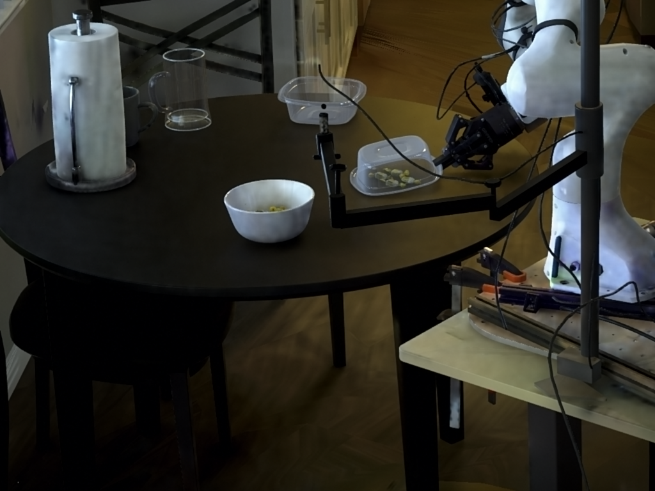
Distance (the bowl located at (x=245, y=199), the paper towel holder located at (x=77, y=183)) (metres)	0.39
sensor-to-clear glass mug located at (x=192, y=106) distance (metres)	4.34
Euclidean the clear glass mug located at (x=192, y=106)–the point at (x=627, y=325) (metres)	1.29
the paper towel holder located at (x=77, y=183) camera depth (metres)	4.04
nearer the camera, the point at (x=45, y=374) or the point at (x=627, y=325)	point at (x=627, y=325)
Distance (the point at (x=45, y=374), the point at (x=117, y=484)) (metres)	0.29
